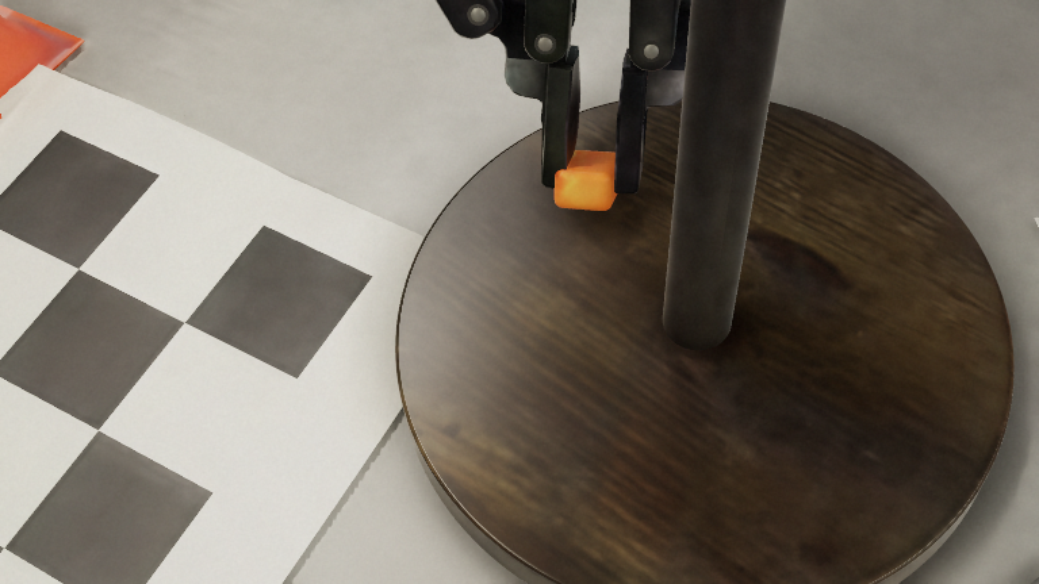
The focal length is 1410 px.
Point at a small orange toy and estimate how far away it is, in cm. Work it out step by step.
Pixel: (594, 184)
Edge pixels: (554, 180), (613, 180)
Apparent size = 613 - 554 = 59 px
True size ≈ 1.7 cm
Depth = focal length · true size / apparent size = 1410 · 1.7 / 59 = 40.6 cm
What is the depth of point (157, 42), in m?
0.479
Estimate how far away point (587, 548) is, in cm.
35.6
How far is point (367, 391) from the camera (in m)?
0.399
